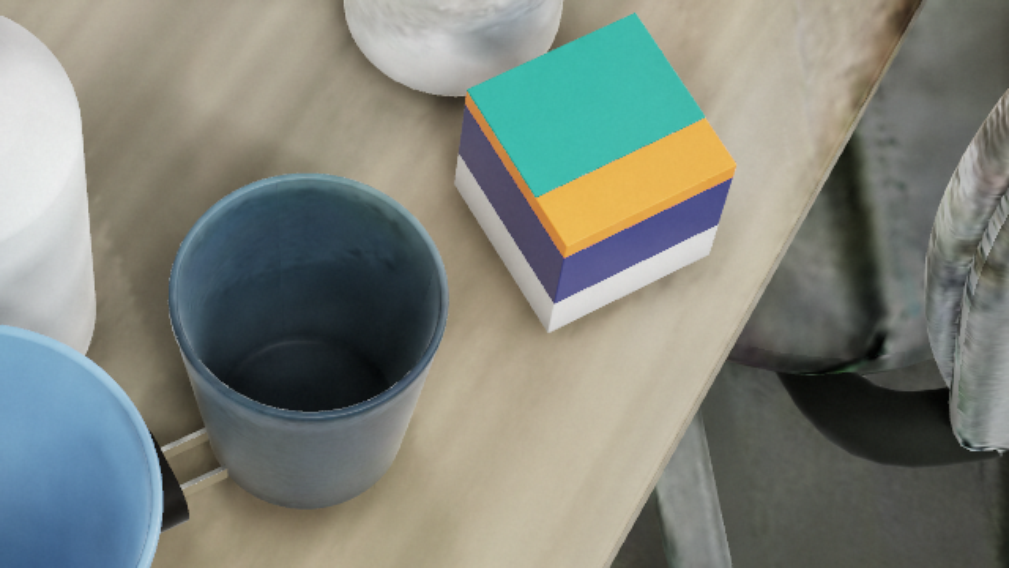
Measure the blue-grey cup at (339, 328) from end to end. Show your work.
True span: about 7.1 cm
Edge pixels: (189, 378), (449, 292)
Apparent span = sqrt((449 - 189)^2 + (378 - 292)^2) = 274 px
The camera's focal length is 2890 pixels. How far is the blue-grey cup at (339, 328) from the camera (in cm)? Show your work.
Distance from the camera = focal length * true span / apparent span = 2890 * 7.1 / 274 = 74.9 cm
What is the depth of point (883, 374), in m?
1.653
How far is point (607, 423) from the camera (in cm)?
83.3
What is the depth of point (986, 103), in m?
1.123
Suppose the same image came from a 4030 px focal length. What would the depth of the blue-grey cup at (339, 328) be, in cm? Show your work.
Distance from the camera = focal length * true span / apparent span = 4030 * 7.1 / 274 = 104.4 cm
